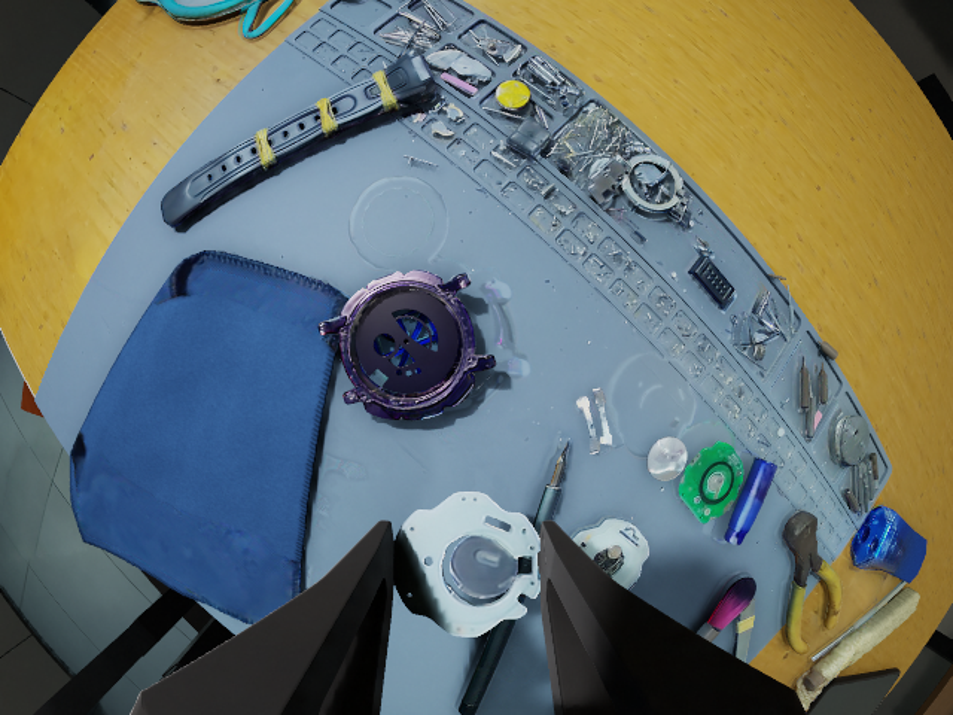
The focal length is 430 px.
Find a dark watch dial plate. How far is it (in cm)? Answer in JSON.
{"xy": [384, 321], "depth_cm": 15.5}
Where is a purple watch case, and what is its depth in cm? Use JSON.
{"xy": [365, 388], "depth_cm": 15.2}
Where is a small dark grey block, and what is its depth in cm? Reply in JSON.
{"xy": [539, 139], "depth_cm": 15.9}
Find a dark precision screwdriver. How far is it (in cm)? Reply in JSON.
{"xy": [469, 708], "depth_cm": 16.4}
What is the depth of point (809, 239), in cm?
17.5
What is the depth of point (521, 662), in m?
0.175
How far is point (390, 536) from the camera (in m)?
0.100
